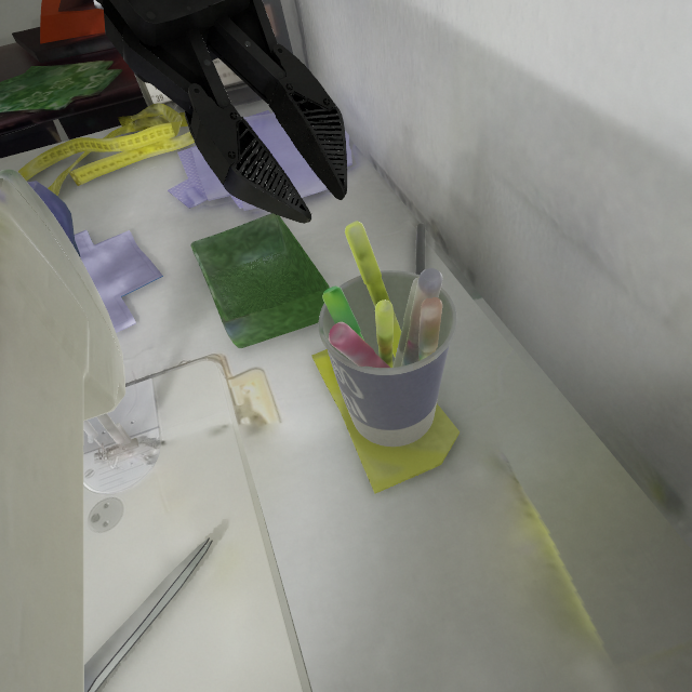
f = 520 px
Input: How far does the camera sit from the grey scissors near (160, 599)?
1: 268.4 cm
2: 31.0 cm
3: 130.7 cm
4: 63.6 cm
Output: 2
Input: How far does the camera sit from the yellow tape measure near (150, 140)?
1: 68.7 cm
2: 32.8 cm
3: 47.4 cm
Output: 1
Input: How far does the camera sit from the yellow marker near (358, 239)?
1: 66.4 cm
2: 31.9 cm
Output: 2
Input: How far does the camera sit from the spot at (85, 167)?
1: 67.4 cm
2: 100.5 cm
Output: 1
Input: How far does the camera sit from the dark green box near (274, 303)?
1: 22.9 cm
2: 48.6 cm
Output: 2
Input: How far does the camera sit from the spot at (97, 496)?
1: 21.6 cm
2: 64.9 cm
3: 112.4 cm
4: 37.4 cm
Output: 4
